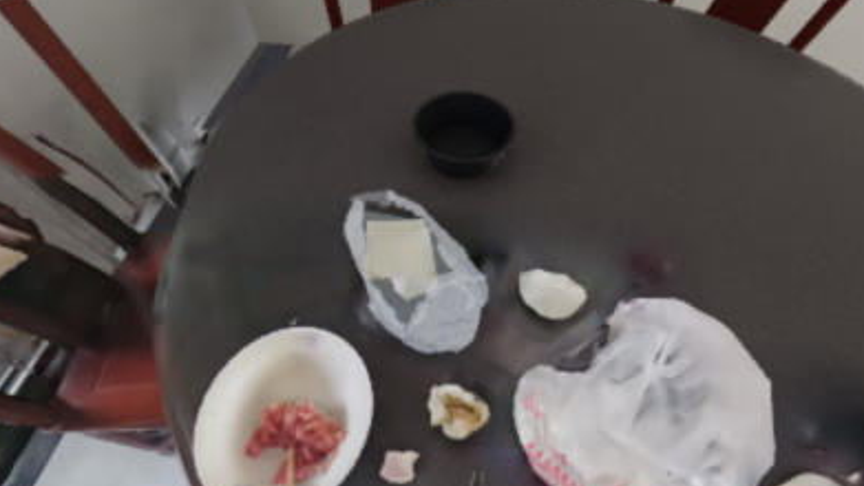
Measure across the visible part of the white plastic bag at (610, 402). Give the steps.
True size ≈ 25.4 cm
Edge pixels: (515, 395), (770, 414)
Apparent size = √((770 − 515)² + (414 − 395)²) = 256 px
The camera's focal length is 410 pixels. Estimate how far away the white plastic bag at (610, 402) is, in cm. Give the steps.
Distance from the camera = focal length × true size ÷ apparent size = 410 × 25.4 ÷ 256 = 40.7 cm
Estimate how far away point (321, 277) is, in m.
0.573
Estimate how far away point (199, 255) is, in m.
0.593
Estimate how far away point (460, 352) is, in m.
0.511
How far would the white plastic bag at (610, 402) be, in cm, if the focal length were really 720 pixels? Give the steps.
Distance from the camera = focal length × true size ÷ apparent size = 720 × 25.4 ÷ 256 = 71.4 cm
